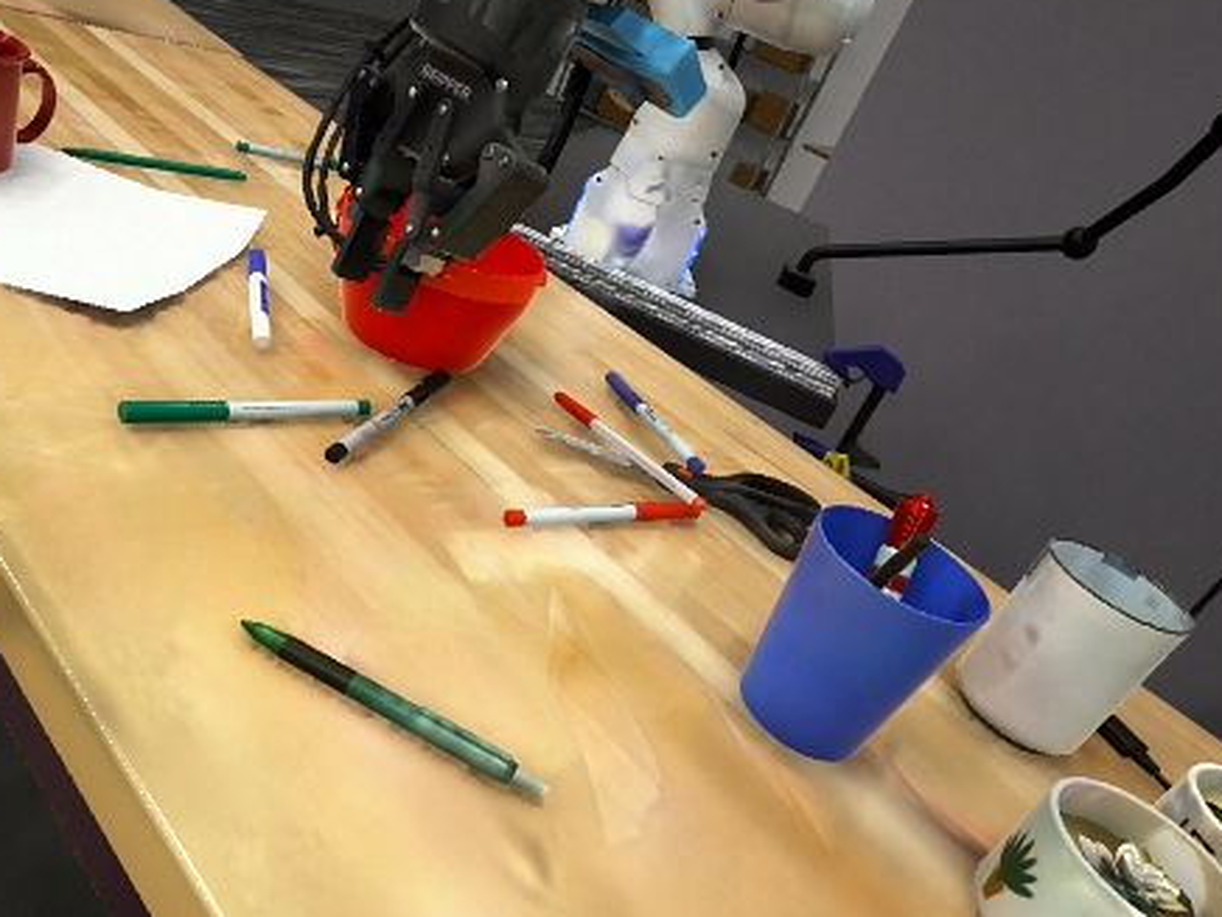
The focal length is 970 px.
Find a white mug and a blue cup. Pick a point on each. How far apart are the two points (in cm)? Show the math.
White mug: at (1021, 688), depth ≈ 49.4 cm
Blue cup: at (864, 637), depth ≈ 40.0 cm
Difference in the image plane ≈ 12.3 cm
Depth difference = 49.4 - 40.0 = 9.4 cm
Straight-line distance = √(difference in the image plane² + depth difference²) = √(12.3² + 9.4²) = 15.5 cm
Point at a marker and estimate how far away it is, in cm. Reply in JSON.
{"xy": [284, 408], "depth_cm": 51.7}
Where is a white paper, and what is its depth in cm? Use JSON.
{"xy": [63, 217], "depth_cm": 63.3}
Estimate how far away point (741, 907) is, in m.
0.35
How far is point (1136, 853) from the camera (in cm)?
38.7
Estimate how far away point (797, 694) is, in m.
0.43
